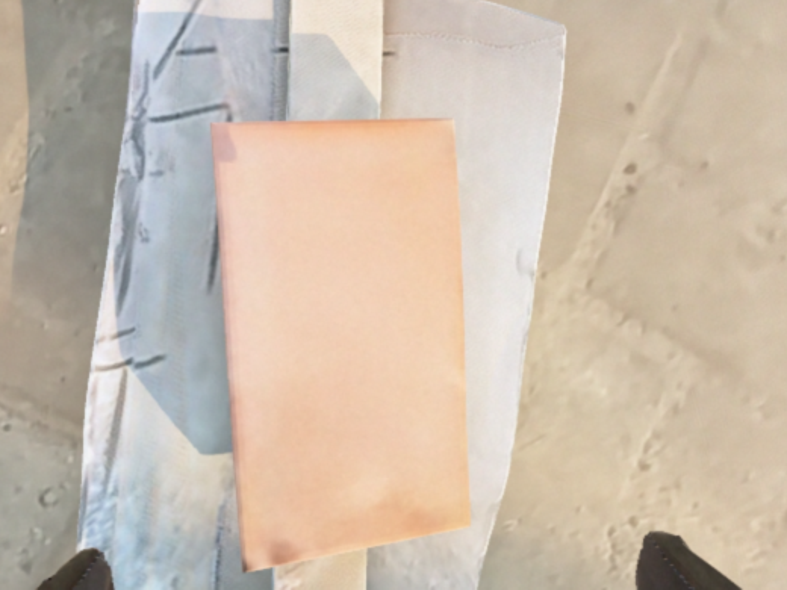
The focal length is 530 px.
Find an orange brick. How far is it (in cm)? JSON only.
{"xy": [357, 285], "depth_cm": 17.8}
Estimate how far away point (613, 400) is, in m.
0.355
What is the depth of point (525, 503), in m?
0.343
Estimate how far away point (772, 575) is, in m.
0.378
